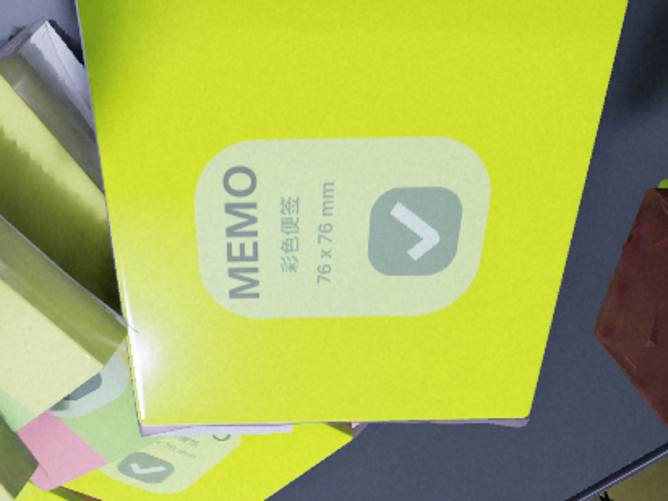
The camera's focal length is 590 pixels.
To line up with pixel (483, 492), the gripper must shift right.
To center on pixel (190, 401), the arm must translate left.
I need to move sideways to line up with the yellow note packet at (240, 101), and the move is 0.8 cm to the left.
The yellow note packet at (240, 101) lies ahead of the gripper tips, along the gripper axis, by 2.2 cm.
The forward distance from the fingertips along the gripper's axis to pixel (196, 10) is 2.3 cm.
